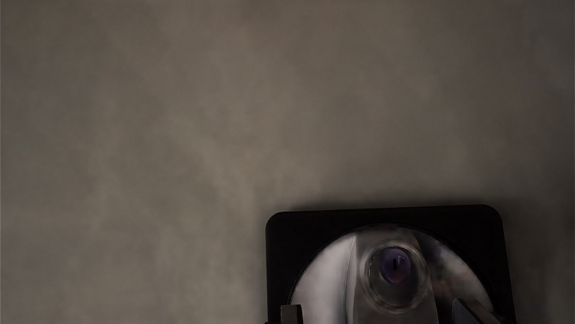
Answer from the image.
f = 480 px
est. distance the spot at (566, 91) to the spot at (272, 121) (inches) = 4.6
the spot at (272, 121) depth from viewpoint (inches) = 7.5
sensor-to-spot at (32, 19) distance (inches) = 7.9
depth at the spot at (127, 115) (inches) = 7.5
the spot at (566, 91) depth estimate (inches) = 7.5
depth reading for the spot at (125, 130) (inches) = 7.5
